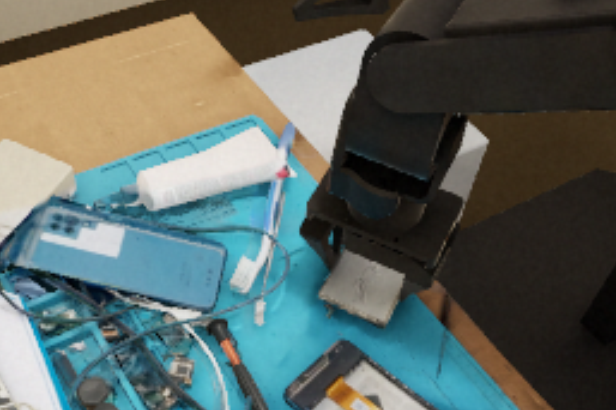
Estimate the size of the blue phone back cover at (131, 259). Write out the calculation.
Physical span ≈ 15.3 cm
Edges: (33, 233), (218, 282)
Apparent span = sqrt((218 - 33)^2 + (282 - 233)^2) = 191 px
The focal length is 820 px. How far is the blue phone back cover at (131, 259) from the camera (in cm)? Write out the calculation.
Depth = focal length * physical span / apparent span = 820 * 15.3 / 191 = 65.7 cm
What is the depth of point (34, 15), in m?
2.045
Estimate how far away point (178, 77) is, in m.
0.864
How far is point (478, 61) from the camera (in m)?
0.448
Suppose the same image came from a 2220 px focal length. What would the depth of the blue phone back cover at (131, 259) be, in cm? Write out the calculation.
Depth = focal length * physical span / apparent span = 2220 * 15.3 / 191 = 177.8 cm
